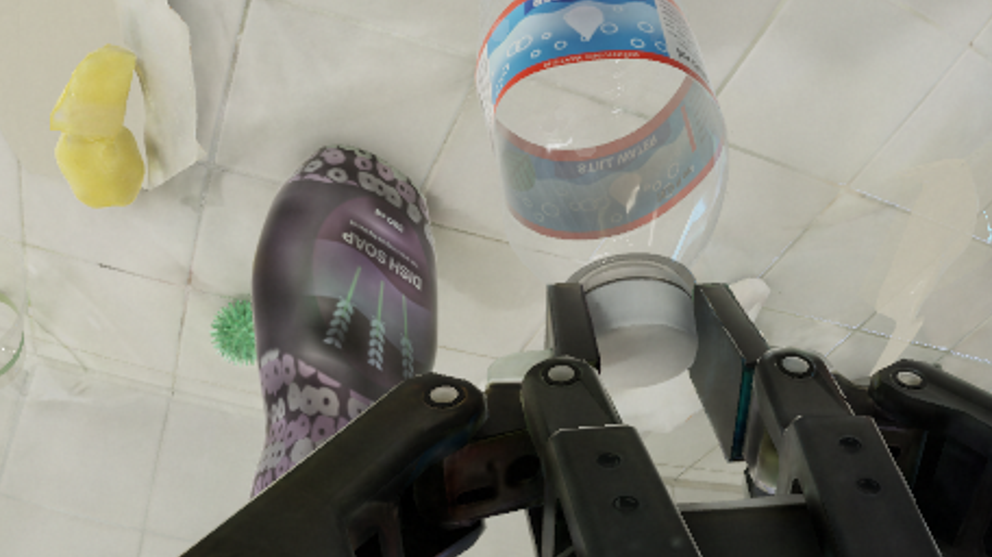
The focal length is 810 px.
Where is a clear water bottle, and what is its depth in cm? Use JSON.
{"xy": [564, 66], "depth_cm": 18.9}
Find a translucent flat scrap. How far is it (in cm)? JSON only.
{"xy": [940, 214], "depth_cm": 44.6}
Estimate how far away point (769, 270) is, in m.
0.486
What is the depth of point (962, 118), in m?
0.395
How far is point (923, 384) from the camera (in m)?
0.115
